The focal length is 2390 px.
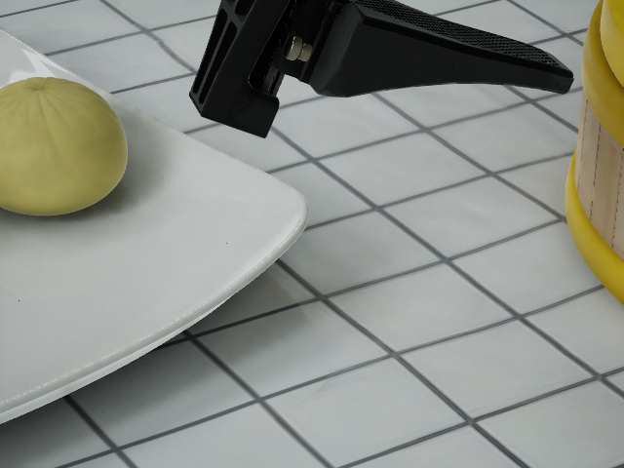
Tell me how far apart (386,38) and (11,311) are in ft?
0.57

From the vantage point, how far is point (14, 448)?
67.0cm

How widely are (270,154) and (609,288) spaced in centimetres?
14.0

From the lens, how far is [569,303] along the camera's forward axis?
748mm

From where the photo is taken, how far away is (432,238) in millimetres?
781

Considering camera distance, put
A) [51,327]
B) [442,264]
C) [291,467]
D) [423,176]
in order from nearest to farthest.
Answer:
[291,467], [51,327], [442,264], [423,176]

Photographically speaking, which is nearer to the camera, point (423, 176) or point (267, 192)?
point (267, 192)

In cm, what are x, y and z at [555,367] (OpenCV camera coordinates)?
(7.3, 4.0, 71.6)

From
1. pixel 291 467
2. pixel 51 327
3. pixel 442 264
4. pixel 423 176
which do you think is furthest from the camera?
pixel 423 176

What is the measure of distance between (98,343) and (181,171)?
99mm

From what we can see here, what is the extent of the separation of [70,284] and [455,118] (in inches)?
7.25

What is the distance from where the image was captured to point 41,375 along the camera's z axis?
0.69 meters

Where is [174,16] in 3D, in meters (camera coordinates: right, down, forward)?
(-0.053, -0.084, 0.926)

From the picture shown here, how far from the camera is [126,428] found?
2.233ft

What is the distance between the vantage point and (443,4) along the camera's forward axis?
94.6cm

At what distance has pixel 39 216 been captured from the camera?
2.537 ft

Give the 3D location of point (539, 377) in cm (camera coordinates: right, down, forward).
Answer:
(6.8, 4.3, 71.0)

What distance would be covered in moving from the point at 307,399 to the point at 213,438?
33 mm

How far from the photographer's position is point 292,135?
84.3 cm

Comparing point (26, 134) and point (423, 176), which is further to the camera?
point (423, 176)

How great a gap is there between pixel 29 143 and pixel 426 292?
5.27 inches

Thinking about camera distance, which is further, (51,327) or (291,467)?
(51,327)

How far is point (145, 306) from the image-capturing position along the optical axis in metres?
0.72
